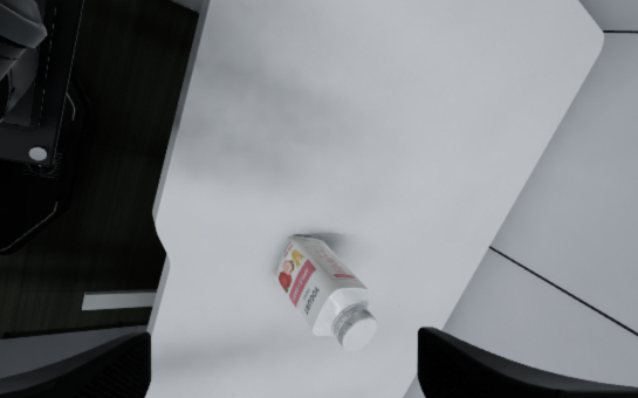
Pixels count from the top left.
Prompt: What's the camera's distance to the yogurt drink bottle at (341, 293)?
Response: 30.9 centimeters.

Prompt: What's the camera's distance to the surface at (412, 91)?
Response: 37.8 centimeters.

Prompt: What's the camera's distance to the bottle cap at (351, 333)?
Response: 29.6 centimeters.

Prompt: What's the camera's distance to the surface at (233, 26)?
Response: 24.9 centimeters.

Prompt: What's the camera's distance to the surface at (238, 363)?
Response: 42.8 centimeters.

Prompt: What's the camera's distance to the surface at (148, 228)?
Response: 104.9 centimeters.

